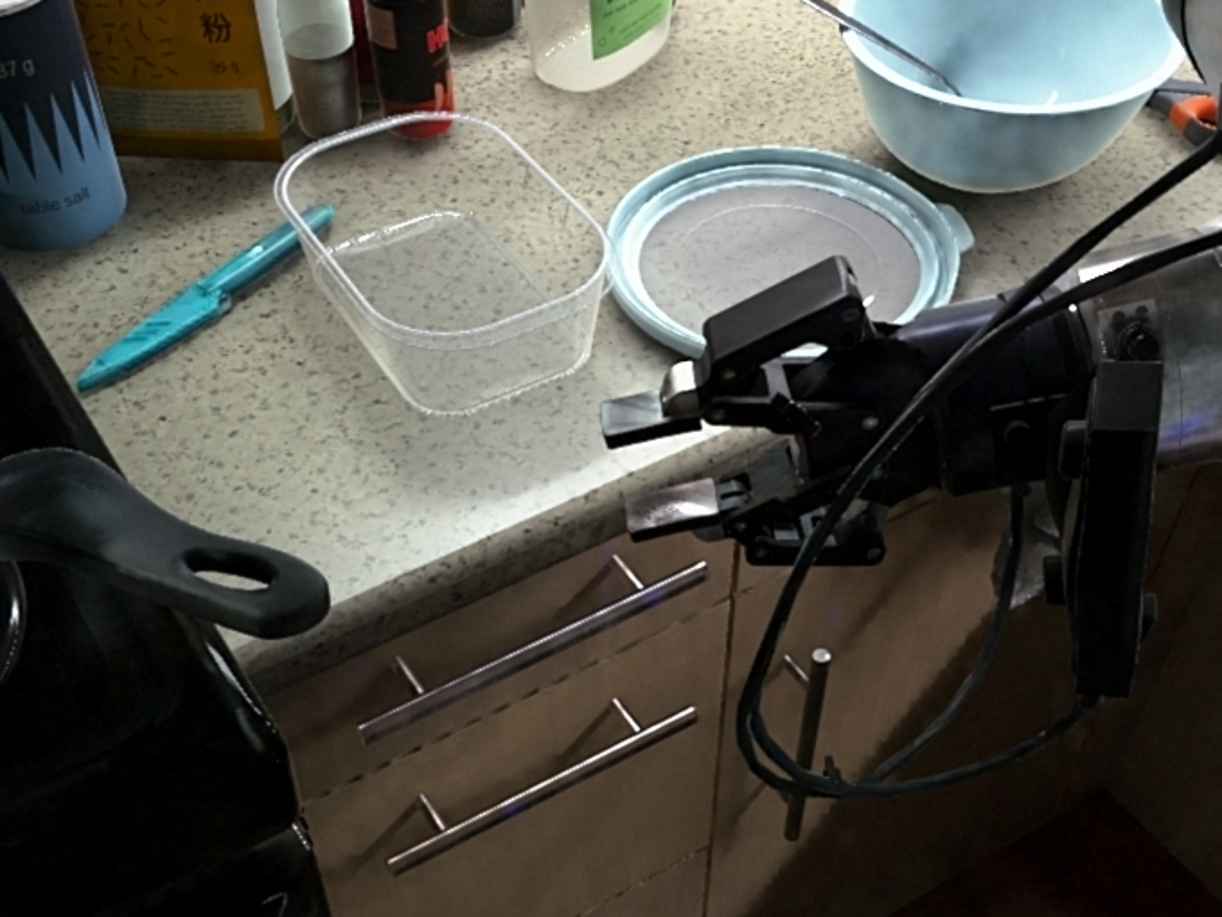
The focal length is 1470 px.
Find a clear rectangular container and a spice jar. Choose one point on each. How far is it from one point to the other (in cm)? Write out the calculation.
Clear rectangular container: at (473, 304), depth ~ 78.7 cm
Spice jar: at (320, 81), depth ~ 86.3 cm
Gap in the image plane ~ 17.7 cm
Depth gap = 86.3 - 78.7 = 7.6 cm
Total distance = sqrt(gap in the image plane**2 + depth gap**2) = sqrt(17.7**2 + 7.6**2) = 19.3 cm
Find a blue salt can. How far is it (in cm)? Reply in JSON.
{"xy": [45, 186], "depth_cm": 80.6}
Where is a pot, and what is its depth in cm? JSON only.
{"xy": [35, 495], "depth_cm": 48.7}
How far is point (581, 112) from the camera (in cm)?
91.0
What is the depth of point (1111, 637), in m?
0.529
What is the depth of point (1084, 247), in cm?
45.8
